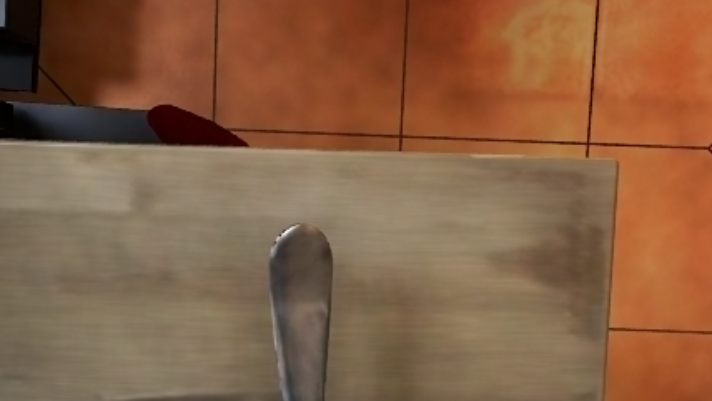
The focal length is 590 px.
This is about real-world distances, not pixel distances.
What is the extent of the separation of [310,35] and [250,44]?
11.6 cm

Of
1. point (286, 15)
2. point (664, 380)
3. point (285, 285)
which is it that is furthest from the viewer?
point (664, 380)

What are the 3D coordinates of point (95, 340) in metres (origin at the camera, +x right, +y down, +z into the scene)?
(-0.101, 0.054, 0.219)

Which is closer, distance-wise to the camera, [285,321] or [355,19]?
[285,321]

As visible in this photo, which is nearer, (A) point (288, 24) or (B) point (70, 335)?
(B) point (70, 335)

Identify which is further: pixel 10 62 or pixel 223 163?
pixel 10 62

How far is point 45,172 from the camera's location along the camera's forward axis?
0.216 meters

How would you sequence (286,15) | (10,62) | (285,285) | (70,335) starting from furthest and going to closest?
(286,15)
(10,62)
(70,335)
(285,285)

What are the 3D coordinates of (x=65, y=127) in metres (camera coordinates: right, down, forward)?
(-0.510, -0.129, 1.000)

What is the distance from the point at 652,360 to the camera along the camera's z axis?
1.207 metres

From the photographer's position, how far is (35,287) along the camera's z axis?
21.7cm

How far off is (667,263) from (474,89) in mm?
513

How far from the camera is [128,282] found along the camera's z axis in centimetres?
21.9

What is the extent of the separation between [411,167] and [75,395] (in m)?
0.157

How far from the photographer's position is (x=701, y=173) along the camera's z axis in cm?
120.0

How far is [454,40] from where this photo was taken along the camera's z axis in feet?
3.785

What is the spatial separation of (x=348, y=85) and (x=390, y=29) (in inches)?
5.23

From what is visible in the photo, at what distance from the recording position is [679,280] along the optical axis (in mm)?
1205

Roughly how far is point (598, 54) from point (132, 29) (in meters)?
0.894

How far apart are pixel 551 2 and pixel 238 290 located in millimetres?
1109

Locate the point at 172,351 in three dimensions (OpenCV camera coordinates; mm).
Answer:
(-71, 59, 222)

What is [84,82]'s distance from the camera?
3.615 feet

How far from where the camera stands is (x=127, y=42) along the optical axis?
3.627ft
